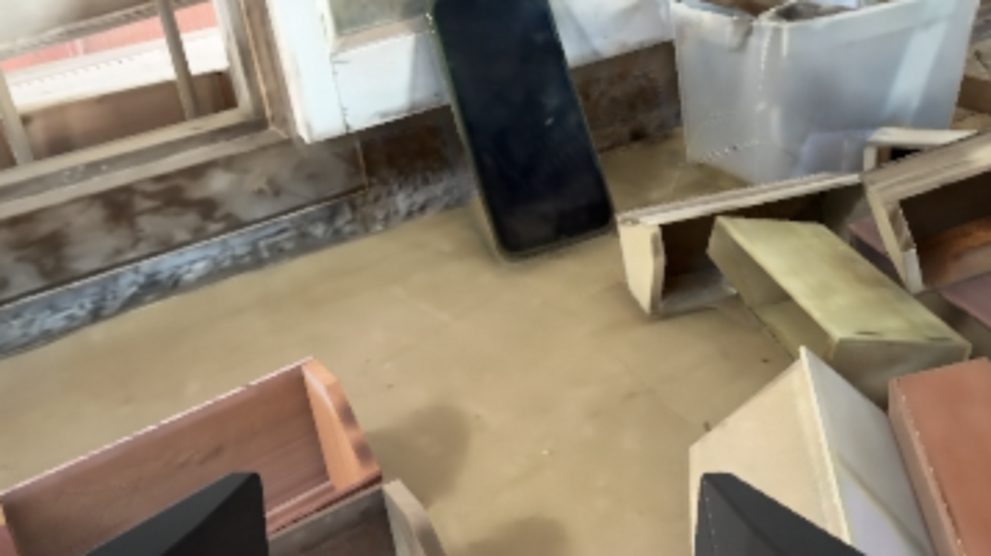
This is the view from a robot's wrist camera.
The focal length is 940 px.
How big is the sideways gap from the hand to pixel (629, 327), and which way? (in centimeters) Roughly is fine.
7 centimeters to the right
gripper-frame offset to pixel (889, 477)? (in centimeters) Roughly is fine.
13 centimeters to the right; 12 centimeters down; 18 centimeters forward
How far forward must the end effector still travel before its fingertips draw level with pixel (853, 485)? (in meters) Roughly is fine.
0.16 meters
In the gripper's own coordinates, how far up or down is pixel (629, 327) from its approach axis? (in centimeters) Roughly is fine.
16 centimeters down
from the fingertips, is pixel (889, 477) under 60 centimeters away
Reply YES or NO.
YES
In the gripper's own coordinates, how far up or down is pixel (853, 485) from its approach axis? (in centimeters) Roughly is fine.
11 centimeters down
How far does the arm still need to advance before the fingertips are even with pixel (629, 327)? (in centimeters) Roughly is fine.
36 centimeters
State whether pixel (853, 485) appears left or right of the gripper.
right
